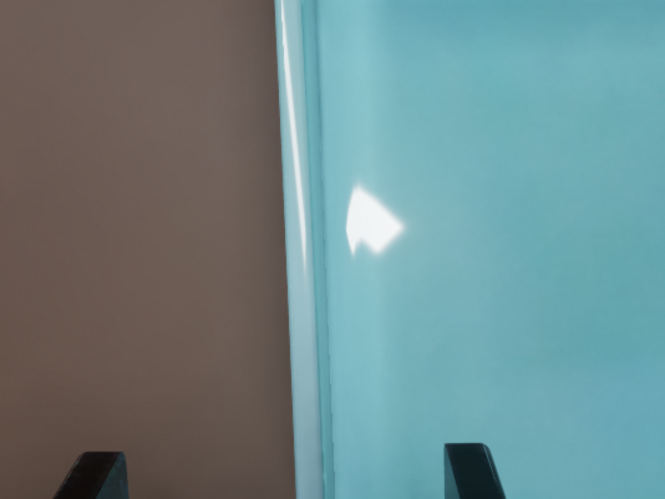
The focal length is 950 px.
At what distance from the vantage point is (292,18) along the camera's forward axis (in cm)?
13.6

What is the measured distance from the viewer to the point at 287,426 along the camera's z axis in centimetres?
23.2

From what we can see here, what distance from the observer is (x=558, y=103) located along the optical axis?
23.8 cm

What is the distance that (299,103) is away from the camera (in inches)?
5.32

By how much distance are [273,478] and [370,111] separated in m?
0.093

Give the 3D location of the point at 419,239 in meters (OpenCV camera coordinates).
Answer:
(0.021, -0.002, 0.233)

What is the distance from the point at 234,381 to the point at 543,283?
0.262 feet

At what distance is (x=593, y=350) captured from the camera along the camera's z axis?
0.234 metres

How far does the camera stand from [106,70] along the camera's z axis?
9.29 inches

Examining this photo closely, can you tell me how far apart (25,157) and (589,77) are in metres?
0.141

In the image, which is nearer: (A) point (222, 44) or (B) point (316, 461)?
(B) point (316, 461)

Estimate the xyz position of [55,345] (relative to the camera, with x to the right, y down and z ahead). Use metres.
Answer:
(-0.067, 0.023, 0.230)

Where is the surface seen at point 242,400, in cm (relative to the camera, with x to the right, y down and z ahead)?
(-2.2, 3.7, 23.2)

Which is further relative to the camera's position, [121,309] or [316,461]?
[121,309]

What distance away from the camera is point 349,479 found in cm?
22.8

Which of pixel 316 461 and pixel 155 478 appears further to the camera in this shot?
pixel 155 478

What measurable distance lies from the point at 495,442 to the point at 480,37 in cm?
10.0

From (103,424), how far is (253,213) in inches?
2.47

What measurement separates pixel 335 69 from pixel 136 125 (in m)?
0.051

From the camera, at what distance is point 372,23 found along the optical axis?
9.32 inches

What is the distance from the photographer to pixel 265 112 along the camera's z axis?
238 mm
